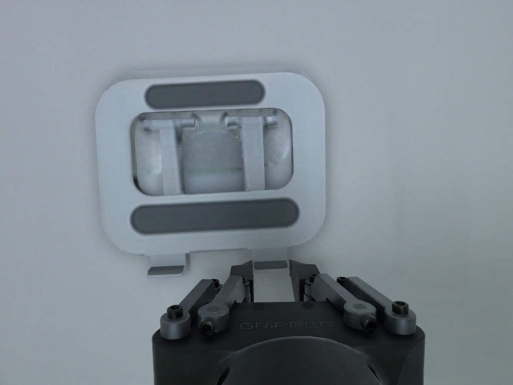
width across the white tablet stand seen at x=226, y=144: 15.2 centimeters
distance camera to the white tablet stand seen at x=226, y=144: 23.5 centimeters
